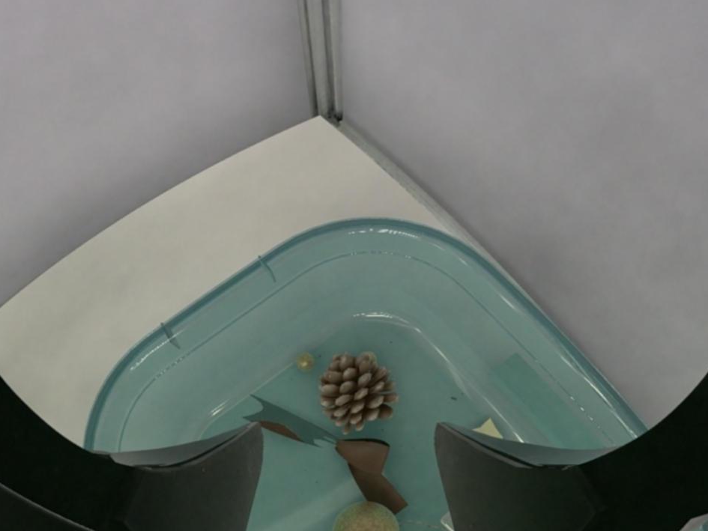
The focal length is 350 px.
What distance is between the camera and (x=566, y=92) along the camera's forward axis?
16.7 cm

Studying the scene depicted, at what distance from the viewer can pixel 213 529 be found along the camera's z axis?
0.066m

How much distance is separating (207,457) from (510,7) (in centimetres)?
25.9

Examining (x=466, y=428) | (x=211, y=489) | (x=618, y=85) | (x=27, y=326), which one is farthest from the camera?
(x=27, y=326)

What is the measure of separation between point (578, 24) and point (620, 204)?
110 mm

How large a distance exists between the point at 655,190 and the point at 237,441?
0.772ft

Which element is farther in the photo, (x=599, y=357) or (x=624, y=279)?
(x=599, y=357)

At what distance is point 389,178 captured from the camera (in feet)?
1.082

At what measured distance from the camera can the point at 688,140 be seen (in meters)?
0.115

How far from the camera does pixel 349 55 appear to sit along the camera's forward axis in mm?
325

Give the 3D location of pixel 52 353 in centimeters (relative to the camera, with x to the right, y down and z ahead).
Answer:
(-27.2, 8.1, 22.8)

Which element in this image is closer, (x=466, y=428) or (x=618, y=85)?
(x=466, y=428)

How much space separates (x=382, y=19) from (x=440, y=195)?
0.584 ft

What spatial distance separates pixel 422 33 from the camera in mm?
232

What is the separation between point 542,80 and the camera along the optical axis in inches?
6.96

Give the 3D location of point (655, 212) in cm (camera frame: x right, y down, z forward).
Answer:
(17.9, -3.1, 15.3)

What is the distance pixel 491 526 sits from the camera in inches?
2.57

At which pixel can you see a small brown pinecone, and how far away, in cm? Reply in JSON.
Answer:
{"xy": [358, 402], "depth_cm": 19.3}
